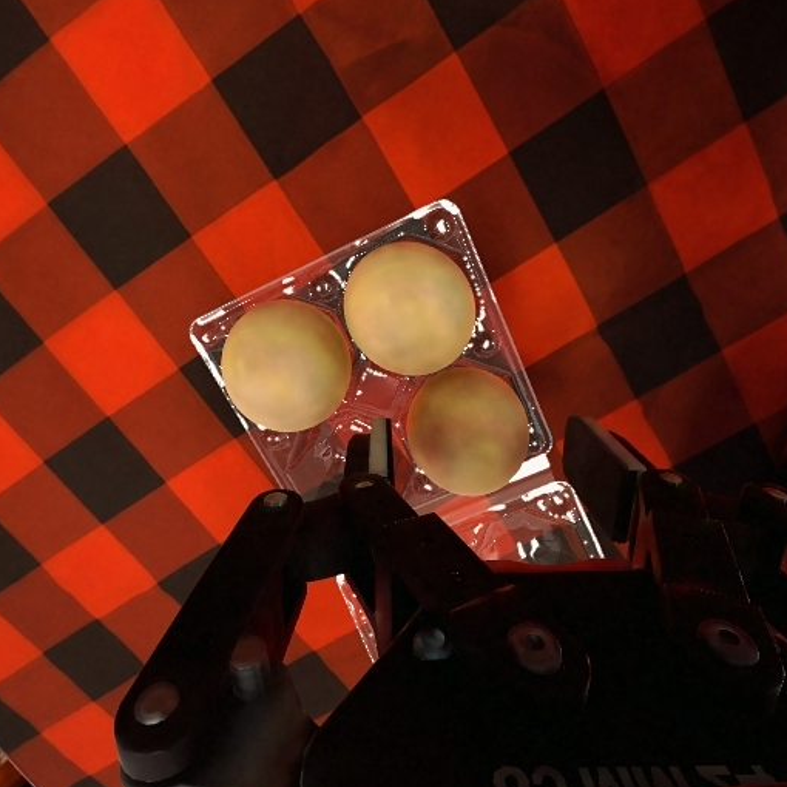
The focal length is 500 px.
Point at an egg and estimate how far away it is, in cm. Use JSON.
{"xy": [479, 422], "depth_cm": 15.9}
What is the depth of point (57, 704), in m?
0.276
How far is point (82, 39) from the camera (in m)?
0.181
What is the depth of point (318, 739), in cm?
6.3
